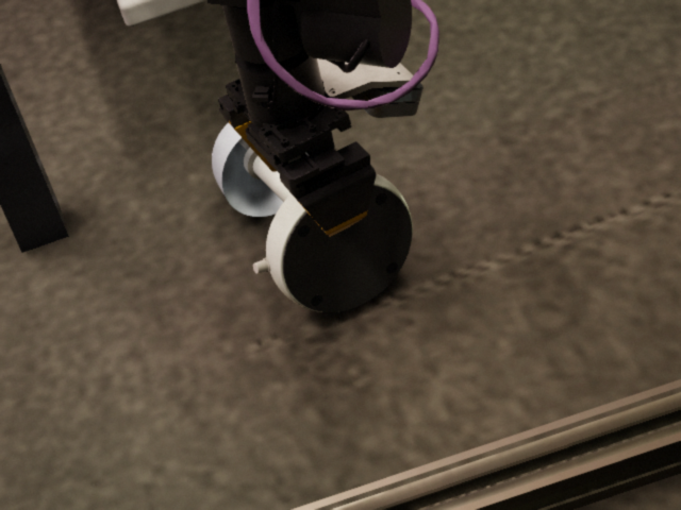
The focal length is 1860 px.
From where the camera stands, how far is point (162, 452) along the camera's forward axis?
1.398m

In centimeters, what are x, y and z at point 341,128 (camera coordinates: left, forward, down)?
(0.0, 132.0, -9.0)

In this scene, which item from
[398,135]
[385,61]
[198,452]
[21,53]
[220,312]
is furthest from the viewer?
[21,53]

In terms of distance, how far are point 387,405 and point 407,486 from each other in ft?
0.370

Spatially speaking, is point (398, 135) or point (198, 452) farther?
point (398, 135)

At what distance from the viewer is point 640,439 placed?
127.6 centimetres

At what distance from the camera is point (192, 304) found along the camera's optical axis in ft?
4.920

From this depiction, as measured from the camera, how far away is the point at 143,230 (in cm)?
157.1

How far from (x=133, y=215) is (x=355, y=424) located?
0.321 m

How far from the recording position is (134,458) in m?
1.399

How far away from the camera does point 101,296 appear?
5.003 feet

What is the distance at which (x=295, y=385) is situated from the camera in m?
1.419

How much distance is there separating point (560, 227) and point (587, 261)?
4.5 centimetres

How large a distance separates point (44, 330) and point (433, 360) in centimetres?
32.8

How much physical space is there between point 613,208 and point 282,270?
0.279m

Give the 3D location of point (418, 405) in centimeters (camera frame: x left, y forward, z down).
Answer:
(-5.8, 138.2, 11.2)

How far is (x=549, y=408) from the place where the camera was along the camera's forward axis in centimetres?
135.7

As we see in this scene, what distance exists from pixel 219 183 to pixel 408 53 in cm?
24.9

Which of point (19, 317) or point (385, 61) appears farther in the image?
point (19, 317)

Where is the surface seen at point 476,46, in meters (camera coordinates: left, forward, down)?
(-0.121, 1.655, -0.186)

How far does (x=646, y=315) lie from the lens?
4.597 feet

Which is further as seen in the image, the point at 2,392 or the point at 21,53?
the point at 21,53

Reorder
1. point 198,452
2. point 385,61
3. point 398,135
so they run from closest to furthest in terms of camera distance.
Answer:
1. point 385,61
2. point 198,452
3. point 398,135
